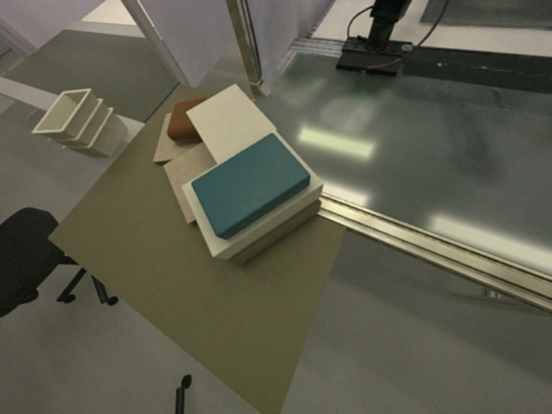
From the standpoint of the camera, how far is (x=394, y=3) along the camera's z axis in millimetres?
436

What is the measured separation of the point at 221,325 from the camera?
33.0 cm

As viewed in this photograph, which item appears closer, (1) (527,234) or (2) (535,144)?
(1) (527,234)

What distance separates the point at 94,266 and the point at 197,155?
0.38 metres

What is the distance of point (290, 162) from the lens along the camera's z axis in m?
0.27

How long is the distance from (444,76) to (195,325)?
881 millimetres

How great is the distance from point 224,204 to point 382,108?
0.50 meters

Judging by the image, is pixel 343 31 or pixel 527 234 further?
pixel 343 31

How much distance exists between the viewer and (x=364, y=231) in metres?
0.35

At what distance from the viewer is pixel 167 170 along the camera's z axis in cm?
46.7

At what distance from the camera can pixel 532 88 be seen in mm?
410

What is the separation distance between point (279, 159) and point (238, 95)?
0.831 ft

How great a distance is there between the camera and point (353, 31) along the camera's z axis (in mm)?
602

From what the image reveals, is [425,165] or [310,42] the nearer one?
[425,165]

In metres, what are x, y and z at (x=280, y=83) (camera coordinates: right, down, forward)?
(0.016, -0.412, 0.558)

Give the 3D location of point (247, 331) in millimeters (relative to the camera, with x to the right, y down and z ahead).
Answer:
(-54, 238, 319)

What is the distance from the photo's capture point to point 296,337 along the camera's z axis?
304 millimetres
